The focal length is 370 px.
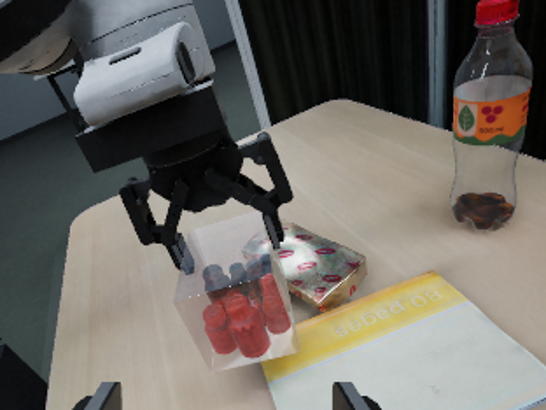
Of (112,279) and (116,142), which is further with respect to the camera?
(112,279)

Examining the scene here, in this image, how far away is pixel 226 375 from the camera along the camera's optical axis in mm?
372

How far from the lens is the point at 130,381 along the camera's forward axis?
15.38 inches

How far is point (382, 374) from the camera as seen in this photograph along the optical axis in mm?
335

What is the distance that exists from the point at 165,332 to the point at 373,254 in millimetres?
275

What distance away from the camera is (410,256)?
1.483ft

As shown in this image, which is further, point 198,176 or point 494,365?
point 494,365

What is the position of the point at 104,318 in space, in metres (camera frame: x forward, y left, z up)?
(0.485, 0.240, -0.160)

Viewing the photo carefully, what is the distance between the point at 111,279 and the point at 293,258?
30.8cm

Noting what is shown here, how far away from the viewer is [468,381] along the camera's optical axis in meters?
0.315

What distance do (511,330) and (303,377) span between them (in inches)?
7.45

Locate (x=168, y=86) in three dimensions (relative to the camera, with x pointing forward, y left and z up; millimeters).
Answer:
(197, 58, 65)

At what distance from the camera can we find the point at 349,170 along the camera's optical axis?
2.109ft

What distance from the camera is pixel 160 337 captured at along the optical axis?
0.434 meters

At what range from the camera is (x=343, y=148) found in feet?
2.342

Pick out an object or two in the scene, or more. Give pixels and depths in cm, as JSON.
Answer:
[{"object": "clear bottle", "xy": [504, 90], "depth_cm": 36.1}, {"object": "clear box", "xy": [217, 272], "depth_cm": 28.9}]

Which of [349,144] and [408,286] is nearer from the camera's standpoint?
[408,286]

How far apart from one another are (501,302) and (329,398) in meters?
0.190
